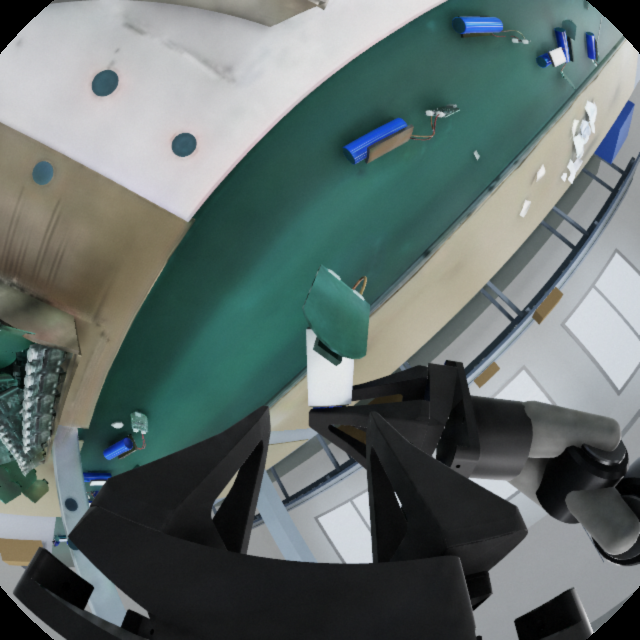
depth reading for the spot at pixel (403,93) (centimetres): 21
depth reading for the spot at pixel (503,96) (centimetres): 26
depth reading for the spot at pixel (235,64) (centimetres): 13
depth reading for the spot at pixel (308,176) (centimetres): 24
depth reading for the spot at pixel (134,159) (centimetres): 14
